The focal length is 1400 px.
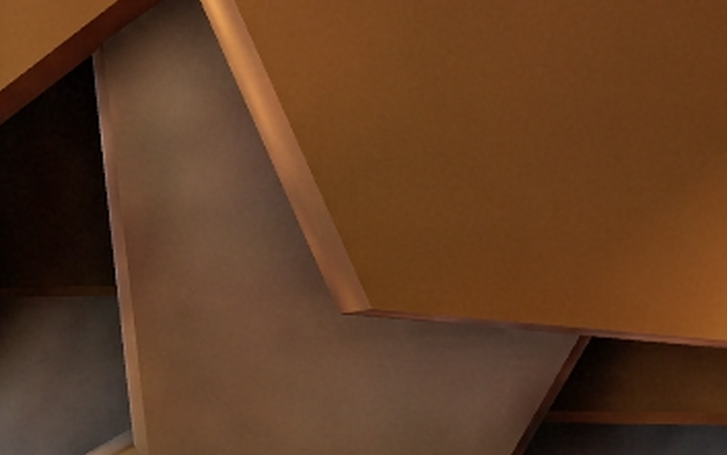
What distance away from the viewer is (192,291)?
10.2cm

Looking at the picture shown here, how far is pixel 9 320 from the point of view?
0.116 metres

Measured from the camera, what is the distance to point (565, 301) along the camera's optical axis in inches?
3.41

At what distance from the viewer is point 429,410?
4.10 inches

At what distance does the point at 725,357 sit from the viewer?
0.379 feet

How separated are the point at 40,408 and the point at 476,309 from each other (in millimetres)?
47

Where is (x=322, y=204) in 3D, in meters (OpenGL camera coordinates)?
(-0.002, 0.001, -0.084)

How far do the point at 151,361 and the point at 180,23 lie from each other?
25mm

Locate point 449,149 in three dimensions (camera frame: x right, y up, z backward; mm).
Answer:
(5, 5, -86)

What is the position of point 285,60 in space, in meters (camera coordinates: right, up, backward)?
(-0.005, 0.010, -0.084)

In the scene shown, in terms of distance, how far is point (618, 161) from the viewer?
0.088m

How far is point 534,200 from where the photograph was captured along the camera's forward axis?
3.42 inches

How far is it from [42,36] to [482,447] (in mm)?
43

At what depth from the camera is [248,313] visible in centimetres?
10.3

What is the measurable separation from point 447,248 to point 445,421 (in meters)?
0.023

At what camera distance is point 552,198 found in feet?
0.286

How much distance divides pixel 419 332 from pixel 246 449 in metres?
0.015

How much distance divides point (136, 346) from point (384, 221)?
26 mm
